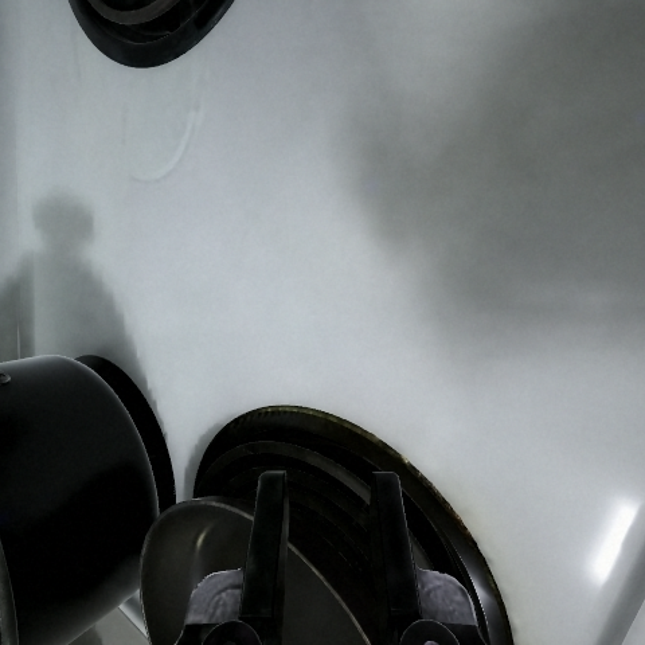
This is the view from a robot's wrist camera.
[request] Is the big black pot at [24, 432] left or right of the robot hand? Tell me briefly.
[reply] From the hand's current position, the big black pot at [24, 432] is to the left.
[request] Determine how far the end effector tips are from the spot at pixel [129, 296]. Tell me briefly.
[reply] Right now, the spot at pixel [129, 296] is 27.9 centimetres from the gripper tips.
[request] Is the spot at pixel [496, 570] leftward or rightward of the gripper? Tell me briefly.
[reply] From the hand's current position, the spot at pixel [496, 570] is to the right.
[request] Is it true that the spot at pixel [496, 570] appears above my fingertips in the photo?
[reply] No.
